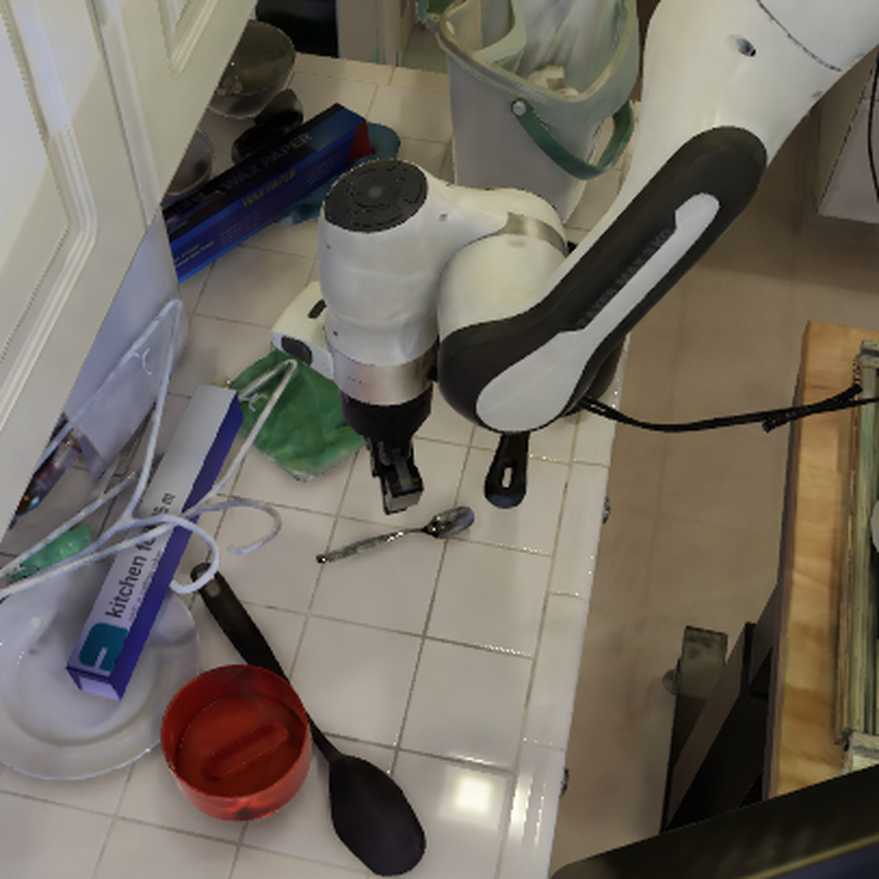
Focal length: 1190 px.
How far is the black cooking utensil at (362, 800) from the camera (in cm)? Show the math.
Actual size ≈ 12.8 cm
Edges: (328, 740), (404, 873)
Size in pixels = √((404 − 328)² + (873 − 740)²) = 153 px
Depth = focal length × actual size / size in pixels = 1190 × 12.8 / 153 = 99.6 cm
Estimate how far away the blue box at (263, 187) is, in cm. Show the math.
Actual size ≈ 7.7 cm
Edges: (244, 158), (282, 216)
Size in pixels = √((282 − 244)² + (216 − 158)²) = 69 px
Depth = focal length × actual size / size in pixels = 1190 × 7.7 / 69 = 132.8 cm
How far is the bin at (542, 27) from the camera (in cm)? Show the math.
Actual size ≈ 21.0 cm
Edges: (446, 55), (638, 55)
Size in pixels = 638 − 446 = 192 px
Depth = focal length × actual size / size in pixels = 1190 × 21.0 / 192 = 130.2 cm
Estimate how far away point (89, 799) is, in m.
1.022
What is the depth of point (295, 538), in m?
1.164
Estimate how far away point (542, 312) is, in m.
0.737
